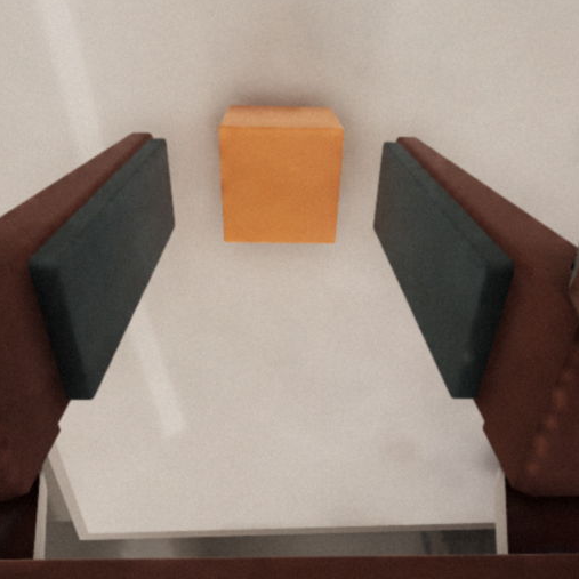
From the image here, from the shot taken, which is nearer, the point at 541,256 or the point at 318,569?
the point at 318,569

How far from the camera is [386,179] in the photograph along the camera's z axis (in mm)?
100

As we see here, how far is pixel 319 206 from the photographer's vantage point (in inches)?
4.55

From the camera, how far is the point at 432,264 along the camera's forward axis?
7.0 centimetres

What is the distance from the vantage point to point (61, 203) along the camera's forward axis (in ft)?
0.206

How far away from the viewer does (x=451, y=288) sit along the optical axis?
62 millimetres

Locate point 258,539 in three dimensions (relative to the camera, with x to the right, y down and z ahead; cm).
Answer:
(-1.5, 12.0, 22.6)

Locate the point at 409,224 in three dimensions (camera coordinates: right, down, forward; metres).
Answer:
(0.020, -0.011, 0.082)

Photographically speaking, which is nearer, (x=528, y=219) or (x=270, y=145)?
(x=528, y=219)

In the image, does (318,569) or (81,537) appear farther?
(81,537)

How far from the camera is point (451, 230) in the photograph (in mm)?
63

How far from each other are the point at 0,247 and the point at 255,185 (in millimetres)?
69

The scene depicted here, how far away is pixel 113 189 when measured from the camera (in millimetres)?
71

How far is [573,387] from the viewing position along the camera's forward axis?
0.043 m

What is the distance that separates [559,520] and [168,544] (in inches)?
8.69

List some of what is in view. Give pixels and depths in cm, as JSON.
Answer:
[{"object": "orange cube", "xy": [284, 187], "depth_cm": 11.3}]
